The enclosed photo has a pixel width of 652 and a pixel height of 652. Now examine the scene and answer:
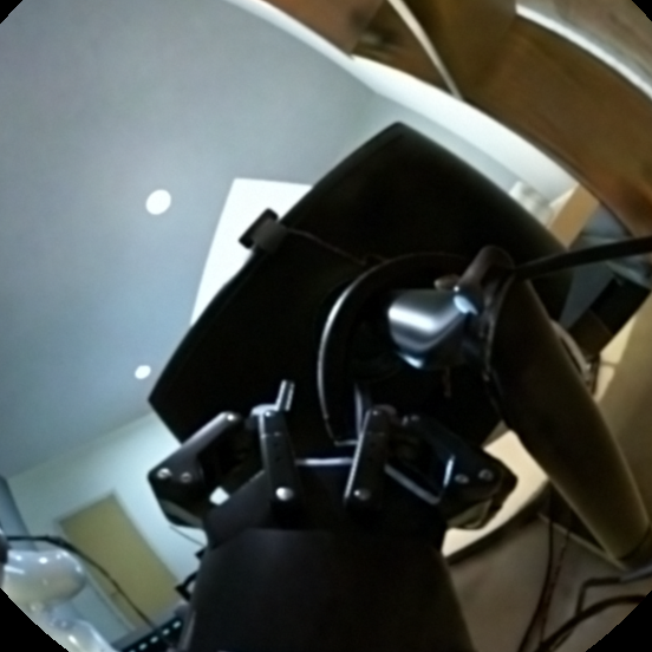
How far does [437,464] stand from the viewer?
0.380 ft

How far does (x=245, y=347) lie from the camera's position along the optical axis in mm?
366

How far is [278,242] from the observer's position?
0.39 m

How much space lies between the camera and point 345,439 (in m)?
0.19

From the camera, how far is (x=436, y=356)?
119 mm

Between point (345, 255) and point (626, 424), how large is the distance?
416mm

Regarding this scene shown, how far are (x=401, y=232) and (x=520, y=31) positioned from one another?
476 millimetres

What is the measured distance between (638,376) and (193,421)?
63.7cm

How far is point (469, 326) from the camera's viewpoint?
0.09 metres

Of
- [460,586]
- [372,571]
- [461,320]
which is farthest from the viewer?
[460,586]

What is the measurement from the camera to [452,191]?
0.36 meters

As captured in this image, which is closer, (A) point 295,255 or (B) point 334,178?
(A) point 295,255

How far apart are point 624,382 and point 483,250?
1.364 ft

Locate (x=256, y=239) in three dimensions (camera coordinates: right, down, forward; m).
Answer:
(-0.102, -0.127, 0.415)

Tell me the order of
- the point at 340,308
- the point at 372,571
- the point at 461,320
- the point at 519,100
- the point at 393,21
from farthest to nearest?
1. the point at 393,21
2. the point at 519,100
3. the point at 340,308
4. the point at 461,320
5. the point at 372,571

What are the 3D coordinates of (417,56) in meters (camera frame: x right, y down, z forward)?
(0.175, -0.505, 0.376)

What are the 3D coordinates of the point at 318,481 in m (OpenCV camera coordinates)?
(-0.003, 0.058, 0.101)

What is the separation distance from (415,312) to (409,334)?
0.038ft

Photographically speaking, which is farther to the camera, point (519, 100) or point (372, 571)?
point (519, 100)

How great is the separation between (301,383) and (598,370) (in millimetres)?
472

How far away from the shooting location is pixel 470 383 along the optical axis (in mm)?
315

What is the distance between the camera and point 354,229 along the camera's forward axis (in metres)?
0.35

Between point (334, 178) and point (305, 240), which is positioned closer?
point (305, 240)
